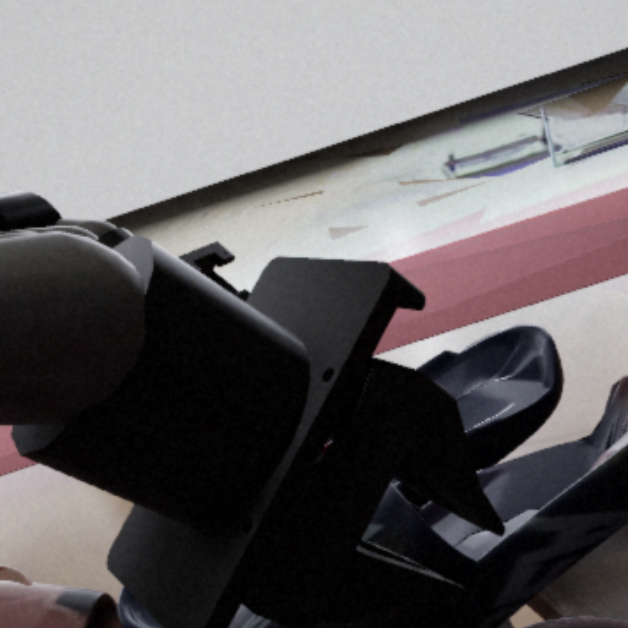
distance camera to the spot at pixel (217, 397) (mm) ... 182
the spot at pixel (108, 355) distance to camera (mm) ... 167
the spot at pixel (584, 464) → the spot at pixel (217, 397) length (mm) ... 228
the spot at pixel (332, 339) range from camera (mm) ... 202
depth at the spot at pixel (586, 598) (mm) ... 443
the spot at pixel (39, 600) rearward offset from the spot at pixel (154, 456) (mm) ... 241
the spot at pixel (584, 464) z distance from camera (mm) ... 354
